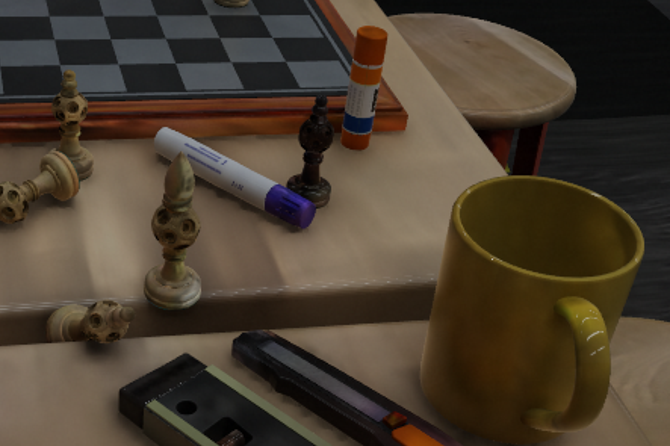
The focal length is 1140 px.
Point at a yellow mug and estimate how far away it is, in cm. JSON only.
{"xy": [513, 289], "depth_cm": 48.7}
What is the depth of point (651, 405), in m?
1.063
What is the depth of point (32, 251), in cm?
62.9
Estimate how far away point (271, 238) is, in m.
0.664
